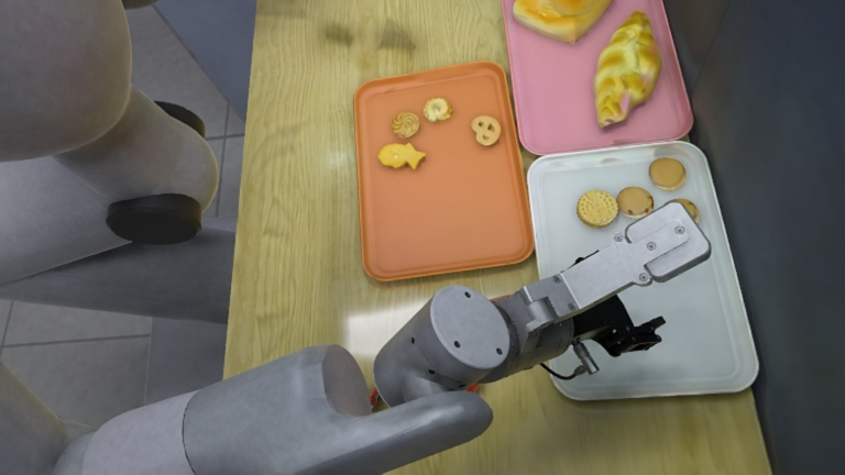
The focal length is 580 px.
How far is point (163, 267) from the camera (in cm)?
91.6
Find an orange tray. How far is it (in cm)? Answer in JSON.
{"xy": [452, 218], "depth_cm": 73.4}
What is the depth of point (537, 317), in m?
0.383
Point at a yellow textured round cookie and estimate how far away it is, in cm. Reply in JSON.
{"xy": [597, 205], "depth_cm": 69.8}
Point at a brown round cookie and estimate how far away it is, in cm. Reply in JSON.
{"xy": [660, 168], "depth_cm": 70.8}
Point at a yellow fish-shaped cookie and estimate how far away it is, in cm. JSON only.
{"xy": [392, 153], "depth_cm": 76.7}
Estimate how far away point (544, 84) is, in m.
0.788
